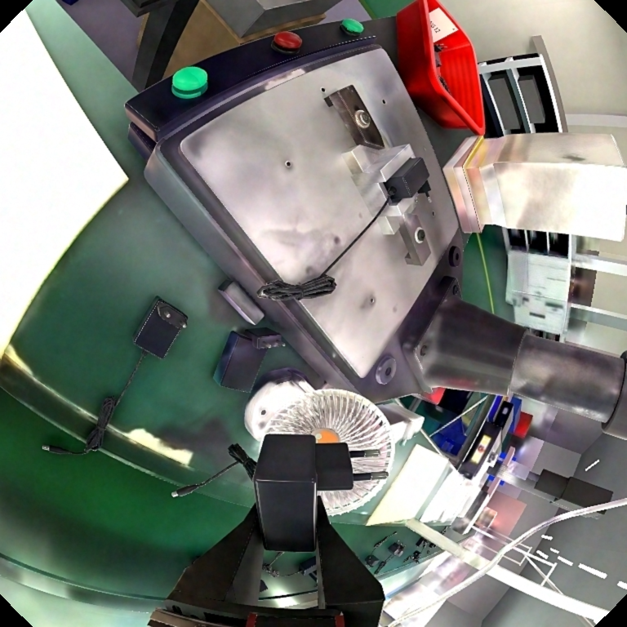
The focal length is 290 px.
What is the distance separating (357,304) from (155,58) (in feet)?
1.94

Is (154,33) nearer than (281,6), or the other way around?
(154,33)

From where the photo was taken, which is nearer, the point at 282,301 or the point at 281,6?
the point at 282,301

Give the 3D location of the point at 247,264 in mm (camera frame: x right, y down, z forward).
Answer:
(-59, -45, 255)

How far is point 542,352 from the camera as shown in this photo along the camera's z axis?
324 mm

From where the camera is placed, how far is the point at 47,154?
0.546 ft

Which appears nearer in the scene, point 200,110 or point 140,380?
point 200,110

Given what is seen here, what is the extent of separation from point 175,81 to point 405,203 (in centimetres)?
26.1

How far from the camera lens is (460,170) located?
0.20 metres

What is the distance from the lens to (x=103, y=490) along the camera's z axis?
261 mm

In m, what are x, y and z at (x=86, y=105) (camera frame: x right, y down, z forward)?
(-0.236, -0.217, 0.179)

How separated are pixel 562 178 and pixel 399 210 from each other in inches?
6.96

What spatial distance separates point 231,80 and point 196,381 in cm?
33.0

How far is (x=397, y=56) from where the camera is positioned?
429 mm

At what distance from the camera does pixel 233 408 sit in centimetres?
36.7

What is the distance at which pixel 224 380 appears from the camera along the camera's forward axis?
0.32 meters

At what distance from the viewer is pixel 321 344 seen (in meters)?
0.33

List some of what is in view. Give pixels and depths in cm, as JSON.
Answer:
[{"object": "black power adapter", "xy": [152, 329], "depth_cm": 26.0}, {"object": "black power brick", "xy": [244, 374], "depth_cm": 33.8}, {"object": "red plastic basket", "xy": [461, 109], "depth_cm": 42.2}, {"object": "ultrasonic welder", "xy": [555, 185], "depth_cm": 14.9}]
